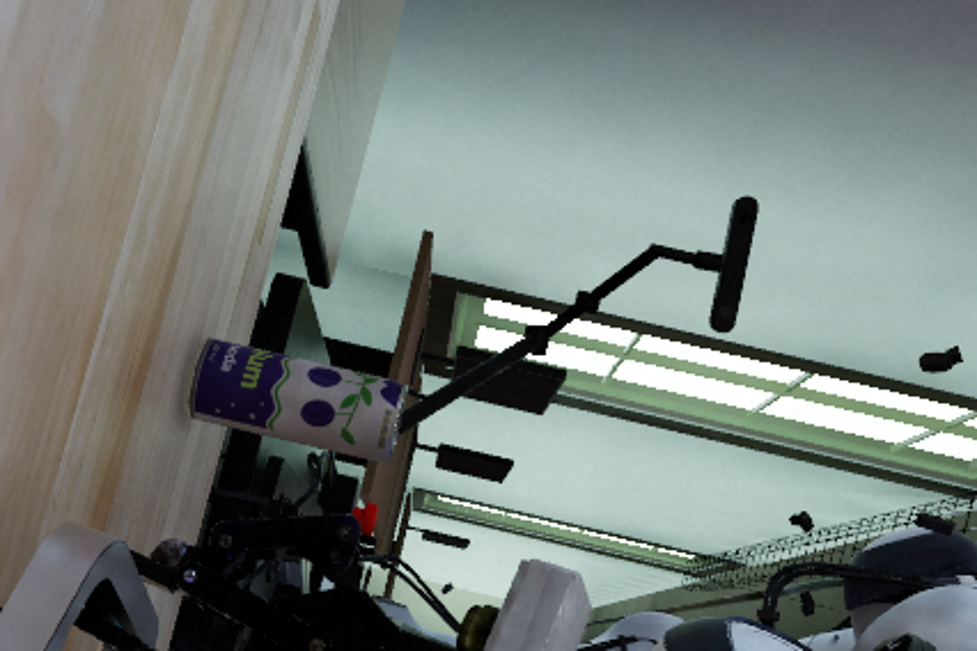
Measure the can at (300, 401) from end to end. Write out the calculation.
Real span ≈ 13.5 cm
Opposite edges: (185, 374), (398, 424)
Span in pixels = √((398 - 185)² + (424 - 374)²) = 219 px
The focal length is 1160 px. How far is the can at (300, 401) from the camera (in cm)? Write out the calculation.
Depth = focal length · real span / span in pixels = 1160 · 13.5 / 219 = 71.5 cm
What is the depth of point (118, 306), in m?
0.555
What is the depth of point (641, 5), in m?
1.995
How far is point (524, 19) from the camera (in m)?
2.118
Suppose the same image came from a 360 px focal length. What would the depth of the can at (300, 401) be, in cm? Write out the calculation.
Depth = focal length · real span / span in pixels = 360 · 13.5 / 219 = 22.2 cm
